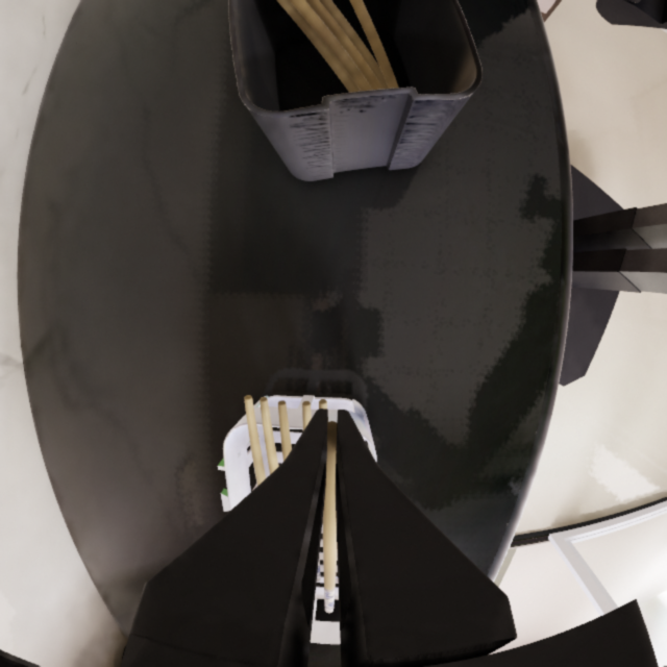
Q: Operator question: how far should I jog the arm left/right and up/down to center on the wooden chopstick at (340, 56), in centimeters?
A: Right: 0.2 cm / up: 14.3 cm
